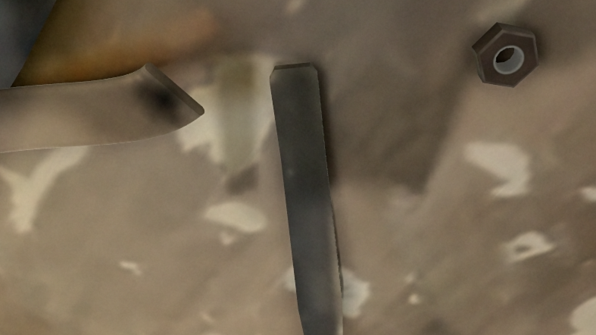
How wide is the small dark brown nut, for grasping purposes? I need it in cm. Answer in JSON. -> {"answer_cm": 1.3}
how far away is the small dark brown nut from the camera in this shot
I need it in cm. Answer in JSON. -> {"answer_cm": 11.4}
